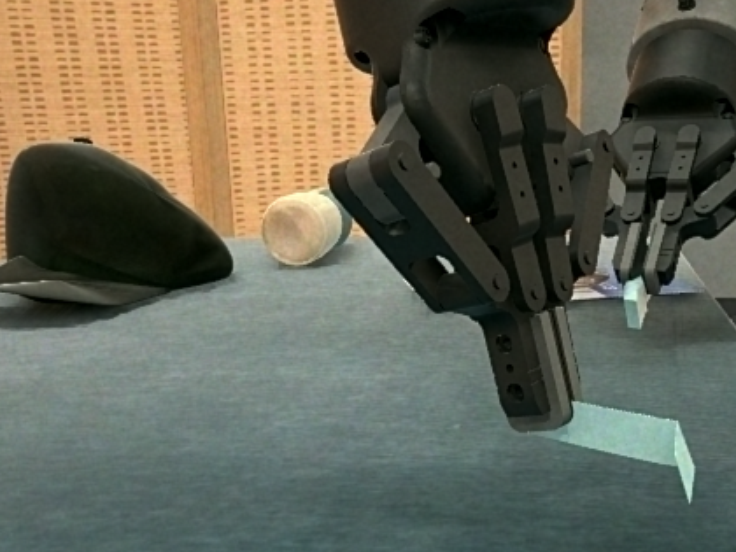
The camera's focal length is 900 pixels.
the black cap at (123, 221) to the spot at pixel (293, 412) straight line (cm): 33.9
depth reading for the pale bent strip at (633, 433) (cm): 27.0
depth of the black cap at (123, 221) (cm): 69.7
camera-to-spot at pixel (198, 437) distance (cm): 38.3
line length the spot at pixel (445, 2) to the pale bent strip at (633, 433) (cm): 13.9
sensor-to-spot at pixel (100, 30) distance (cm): 139.8
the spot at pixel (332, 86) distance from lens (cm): 143.0
